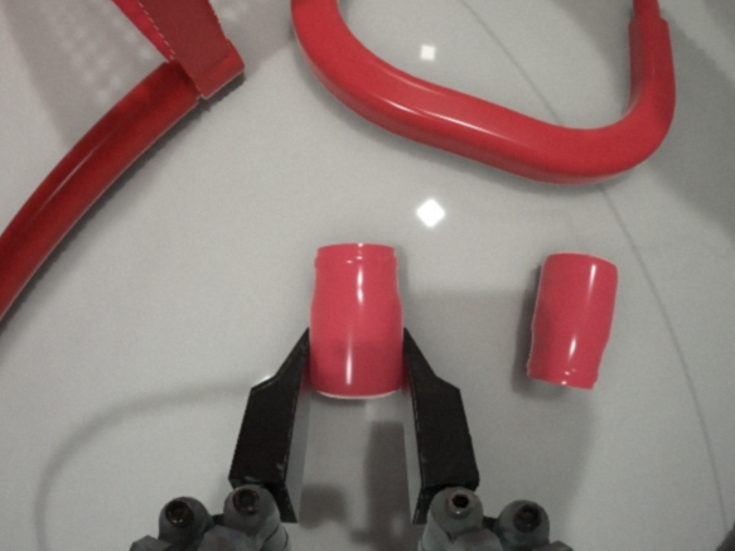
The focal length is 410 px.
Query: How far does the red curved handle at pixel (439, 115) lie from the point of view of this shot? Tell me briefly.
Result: Roughly 12.5 centimeters from the viewpoint.
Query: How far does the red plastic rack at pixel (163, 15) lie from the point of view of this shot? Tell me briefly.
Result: Roughly 9.2 centimeters from the viewpoint.
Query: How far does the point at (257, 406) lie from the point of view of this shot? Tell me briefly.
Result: Roughly 8.8 centimeters from the viewpoint.
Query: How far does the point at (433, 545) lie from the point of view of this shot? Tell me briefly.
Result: Roughly 6.7 centimeters from the viewpoint.
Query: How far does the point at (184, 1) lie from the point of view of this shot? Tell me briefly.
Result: Roughly 9.3 centimeters from the viewpoint.
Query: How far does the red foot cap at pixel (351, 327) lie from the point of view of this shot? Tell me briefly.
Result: Roughly 10.5 centimeters from the viewpoint.
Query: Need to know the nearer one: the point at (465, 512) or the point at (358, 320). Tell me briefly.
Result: It's the point at (465, 512).
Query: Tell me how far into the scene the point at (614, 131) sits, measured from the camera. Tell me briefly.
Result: About 12.6 centimeters from the camera.
